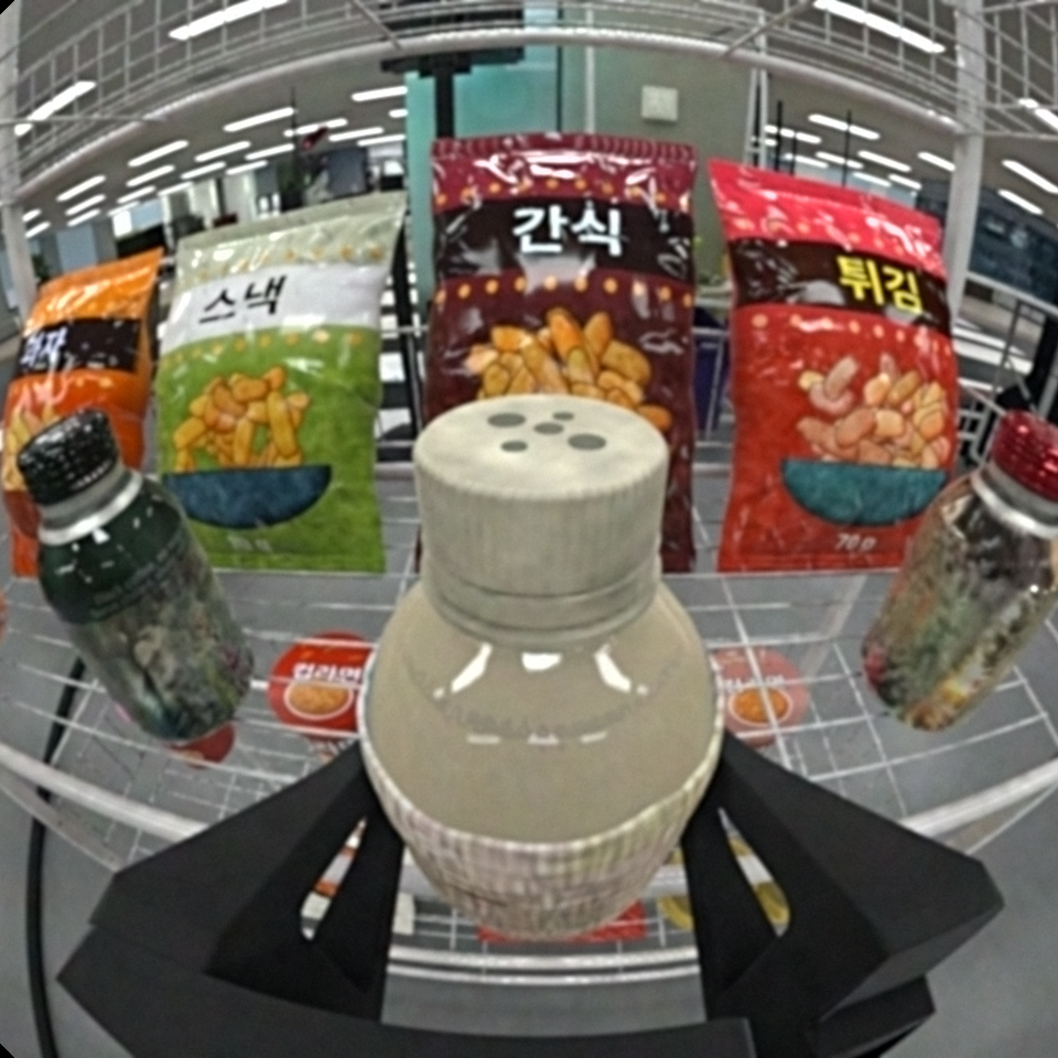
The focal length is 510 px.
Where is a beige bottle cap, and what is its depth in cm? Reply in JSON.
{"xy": [507, 550], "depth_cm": 5.0}
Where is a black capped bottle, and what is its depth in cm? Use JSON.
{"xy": [147, 633], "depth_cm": 13.2}
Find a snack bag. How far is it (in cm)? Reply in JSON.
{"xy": [853, 487], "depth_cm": 22.2}
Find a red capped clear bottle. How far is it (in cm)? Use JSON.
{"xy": [958, 567], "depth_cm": 13.4}
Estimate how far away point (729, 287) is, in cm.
148.9
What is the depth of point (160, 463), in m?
0.235
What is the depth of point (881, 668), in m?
0.173
